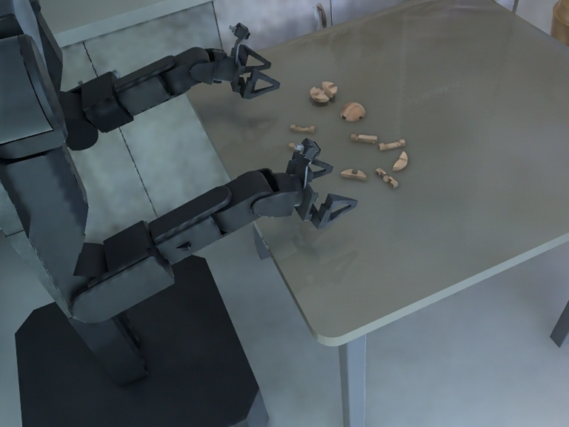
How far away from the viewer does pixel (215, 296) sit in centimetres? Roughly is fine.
About 161cm.
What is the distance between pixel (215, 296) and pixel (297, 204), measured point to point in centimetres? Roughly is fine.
About 75cm.
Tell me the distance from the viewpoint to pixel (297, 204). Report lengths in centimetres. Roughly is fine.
About 95cm.
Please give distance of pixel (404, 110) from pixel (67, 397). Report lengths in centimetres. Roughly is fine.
About 115cm.
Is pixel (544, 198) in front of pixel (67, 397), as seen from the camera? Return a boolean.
True
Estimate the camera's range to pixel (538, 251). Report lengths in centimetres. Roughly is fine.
About 97cm.
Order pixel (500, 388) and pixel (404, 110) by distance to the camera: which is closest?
Pixel (404, 110).
